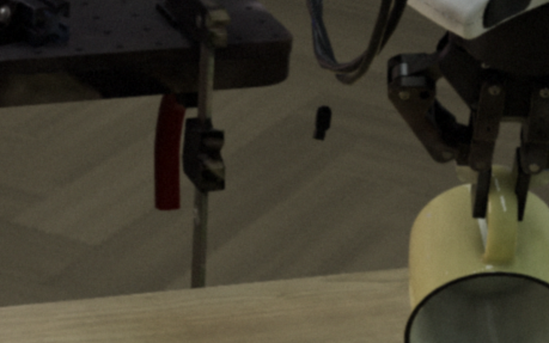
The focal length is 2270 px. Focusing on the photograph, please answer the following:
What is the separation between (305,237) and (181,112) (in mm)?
1480

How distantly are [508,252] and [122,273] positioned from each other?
1871 millimetres

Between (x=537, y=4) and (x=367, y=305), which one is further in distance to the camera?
(x=367, y=305)

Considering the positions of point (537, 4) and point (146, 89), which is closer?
point (537, 4)

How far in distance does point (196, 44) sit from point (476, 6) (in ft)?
2.09

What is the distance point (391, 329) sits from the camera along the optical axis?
55.50 inches

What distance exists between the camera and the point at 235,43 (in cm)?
165.0

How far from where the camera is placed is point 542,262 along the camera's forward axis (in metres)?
1.22

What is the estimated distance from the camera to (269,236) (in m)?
3.18

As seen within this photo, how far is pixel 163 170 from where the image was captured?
173.8cm

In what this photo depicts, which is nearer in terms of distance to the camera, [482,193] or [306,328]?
[482,193]

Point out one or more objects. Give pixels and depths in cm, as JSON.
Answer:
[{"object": "yellow cup", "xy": [500, 267], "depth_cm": 120.7}]

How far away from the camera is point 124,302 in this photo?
1.42 metres

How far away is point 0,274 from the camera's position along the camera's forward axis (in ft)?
9.89

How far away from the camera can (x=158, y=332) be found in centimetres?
138.6

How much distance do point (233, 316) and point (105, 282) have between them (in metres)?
1.61

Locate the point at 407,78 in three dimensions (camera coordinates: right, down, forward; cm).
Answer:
(6.7, -4.7, 114.9)

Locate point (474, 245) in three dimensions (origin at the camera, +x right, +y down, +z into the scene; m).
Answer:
(0.107, 0.040, 1.220)
